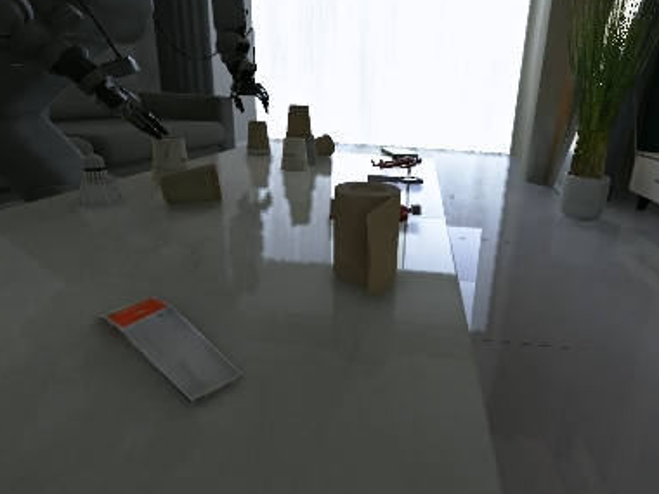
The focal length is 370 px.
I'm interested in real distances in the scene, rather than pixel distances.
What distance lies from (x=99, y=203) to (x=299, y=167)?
43.2cm

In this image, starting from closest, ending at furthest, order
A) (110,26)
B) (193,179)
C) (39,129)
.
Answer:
(193,179)
(110,26)
(39,129)

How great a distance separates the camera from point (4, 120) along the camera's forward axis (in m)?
1.06

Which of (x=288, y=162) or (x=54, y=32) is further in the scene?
(x=288, y=162)

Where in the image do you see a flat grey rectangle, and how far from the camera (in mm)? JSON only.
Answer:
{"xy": [163, 351], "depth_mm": 320}

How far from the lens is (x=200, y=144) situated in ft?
7.60

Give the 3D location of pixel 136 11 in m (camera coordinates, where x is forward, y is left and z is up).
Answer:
(0.938, 0.456, 0.587)

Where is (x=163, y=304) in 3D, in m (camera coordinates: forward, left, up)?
(0.377, 0.140, -0.044)

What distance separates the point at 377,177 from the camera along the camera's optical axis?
2.831ft

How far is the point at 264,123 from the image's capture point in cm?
116.6

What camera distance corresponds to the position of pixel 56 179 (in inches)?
42.37

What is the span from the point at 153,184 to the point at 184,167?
6.8 centimetres

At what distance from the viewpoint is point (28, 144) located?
107.0cm

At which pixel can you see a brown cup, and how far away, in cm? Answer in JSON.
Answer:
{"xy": [188, 189], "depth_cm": 67.6}

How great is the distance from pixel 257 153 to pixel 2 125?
58.9 centimetres

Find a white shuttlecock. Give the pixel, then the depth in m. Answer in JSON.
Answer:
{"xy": [99, 195], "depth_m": 0.694}

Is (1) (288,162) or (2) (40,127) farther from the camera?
(2) (40,127)

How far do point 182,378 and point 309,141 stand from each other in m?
0.83

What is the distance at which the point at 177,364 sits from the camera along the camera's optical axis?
308 mm

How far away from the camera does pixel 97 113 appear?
2317mm

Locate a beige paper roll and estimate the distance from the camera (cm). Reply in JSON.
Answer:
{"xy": [358, 212], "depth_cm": 38.4}
